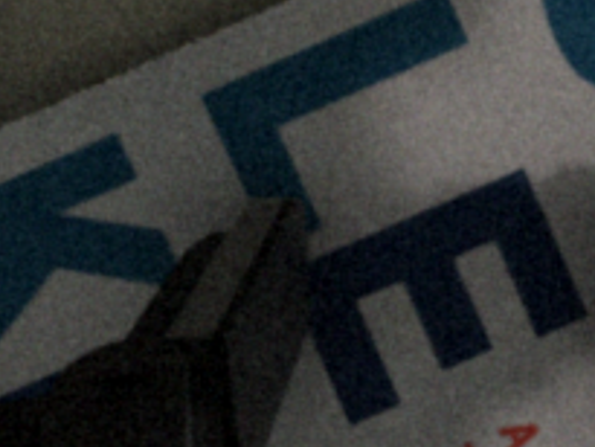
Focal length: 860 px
depth from camera for the point at [381, 178]
(A) 7 centimeters
(B) 14 centimeters
(C) 28 centimeters
(D) 4 centimeters
=> (B)
Depth estimate for the point at [175, 300], please.
(A) 8 centimeters
(B) 11 centimeters
=> (B)
I'm wondering how far the point at [381, 283] is from the point at [242, 419].
(A) 5 centimeters
(B) 9 centimeters
=> (A)
Measure the straight-line distance from the point at [97, 271] to the point at [381, 178].
(A) 21 centimeters
(B) 2 centimeters
(C) 10 centimeters
(D) 5 centimeters
=> (D)
